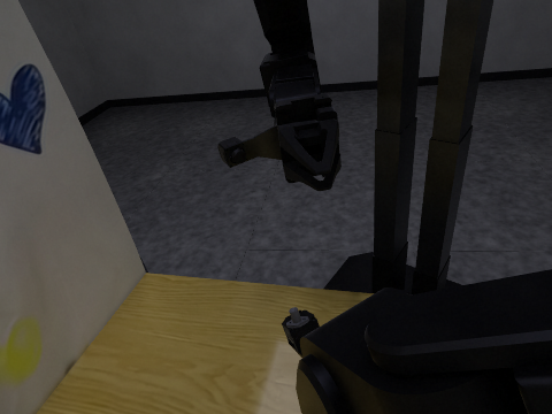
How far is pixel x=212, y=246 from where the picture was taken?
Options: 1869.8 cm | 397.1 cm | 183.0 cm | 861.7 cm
183.0 cm
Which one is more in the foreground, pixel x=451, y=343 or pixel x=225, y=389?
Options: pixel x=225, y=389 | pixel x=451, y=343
pixel x=451, y=343
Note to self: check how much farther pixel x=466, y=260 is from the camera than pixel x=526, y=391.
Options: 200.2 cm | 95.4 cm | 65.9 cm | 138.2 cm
138.2 cm
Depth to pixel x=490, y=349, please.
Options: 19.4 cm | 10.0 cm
10.0 cm
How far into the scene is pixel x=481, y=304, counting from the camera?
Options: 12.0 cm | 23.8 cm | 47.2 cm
12.0 cm
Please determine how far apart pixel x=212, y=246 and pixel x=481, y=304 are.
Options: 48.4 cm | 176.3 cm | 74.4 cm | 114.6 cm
176.3 cm
